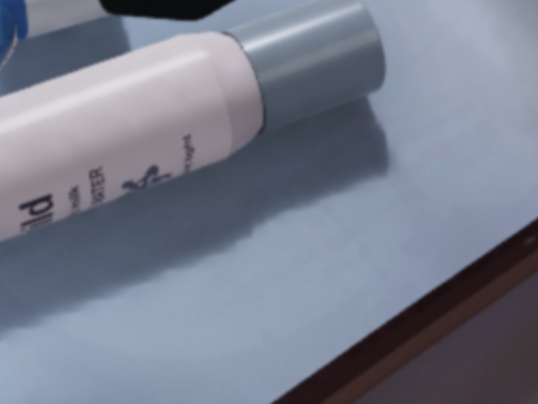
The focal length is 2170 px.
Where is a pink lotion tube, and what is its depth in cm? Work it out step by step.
Location: (17, 144)
Endpoints: (61, 76), (105, 201)
Span in the image = √((105 - 61)² + (201 - 76)²) = 133 px
Physical span ≈ 1.9 cm
Distance = focal length × physical span / span in the image = 2170 × 1.9 / 133 = 31.0 cm
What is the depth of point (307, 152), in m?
0.33
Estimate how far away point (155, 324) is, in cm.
31.1
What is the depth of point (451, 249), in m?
0.32
